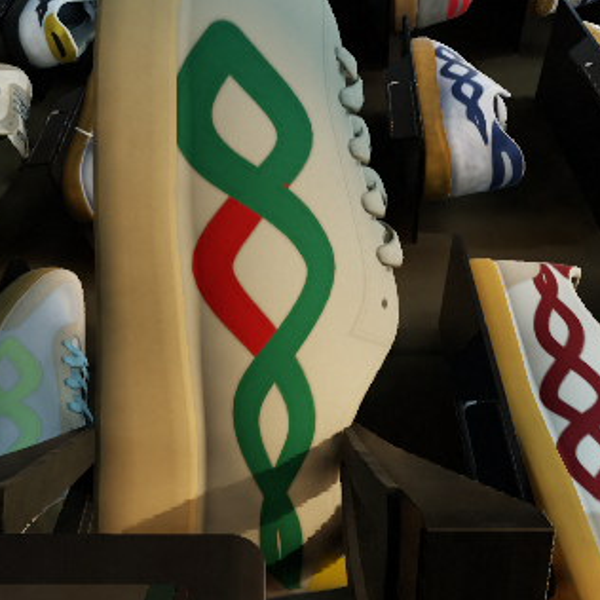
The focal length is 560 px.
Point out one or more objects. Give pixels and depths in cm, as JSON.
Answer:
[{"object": "white sneaker", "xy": [206, 281], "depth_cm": 14.1}]

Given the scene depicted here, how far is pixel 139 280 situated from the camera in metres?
0.14

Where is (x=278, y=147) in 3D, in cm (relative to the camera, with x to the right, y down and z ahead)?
(-0.6, -4.1, 14.0)

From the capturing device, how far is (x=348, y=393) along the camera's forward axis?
15.7 cm

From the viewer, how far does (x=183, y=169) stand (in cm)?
13.4

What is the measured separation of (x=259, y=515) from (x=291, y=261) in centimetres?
6.6

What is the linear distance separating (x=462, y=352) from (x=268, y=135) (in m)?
0.24

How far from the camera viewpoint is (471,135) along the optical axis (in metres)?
0.46

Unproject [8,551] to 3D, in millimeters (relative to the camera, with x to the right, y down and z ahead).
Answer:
(-44, 36, 88)

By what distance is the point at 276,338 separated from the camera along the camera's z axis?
0.476ft

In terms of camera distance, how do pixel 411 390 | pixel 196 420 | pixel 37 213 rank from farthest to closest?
pixel 37 213
pixel 411 390
pixel 196 420

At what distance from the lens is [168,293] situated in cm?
14.0

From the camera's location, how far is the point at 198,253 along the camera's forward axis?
13.9cm

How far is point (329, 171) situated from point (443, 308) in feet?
1.09

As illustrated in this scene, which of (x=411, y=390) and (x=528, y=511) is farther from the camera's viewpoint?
(x=411, y=390)

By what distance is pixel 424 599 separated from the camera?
0.330 ft

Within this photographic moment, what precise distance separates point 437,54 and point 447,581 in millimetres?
528
